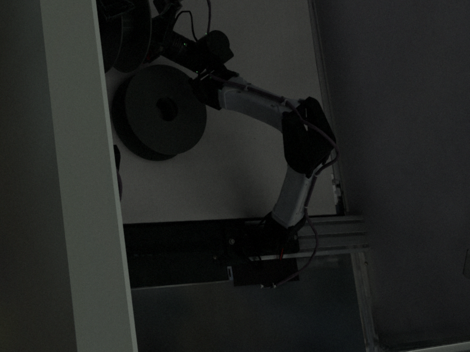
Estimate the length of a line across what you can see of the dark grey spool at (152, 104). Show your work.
Real size ≈ 19.5 cm
Edge pixels: (135, 74), (180, 153)
Size in pixels = √((180 − 135)² + (153 − 74)²) = 91 px
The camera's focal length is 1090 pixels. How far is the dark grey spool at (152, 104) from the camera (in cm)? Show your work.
Depth = focal length × real size / size in pixels = 1090 × 19.5 / 91 = 233.6 cm
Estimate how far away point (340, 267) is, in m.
2.62
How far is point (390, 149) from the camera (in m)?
2.56
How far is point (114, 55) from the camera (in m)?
2.05
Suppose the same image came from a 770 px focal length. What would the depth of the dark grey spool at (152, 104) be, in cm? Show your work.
Depth = focal length × real size / size in pixels = 770 × 19.5 / 91 = 165.0 cm
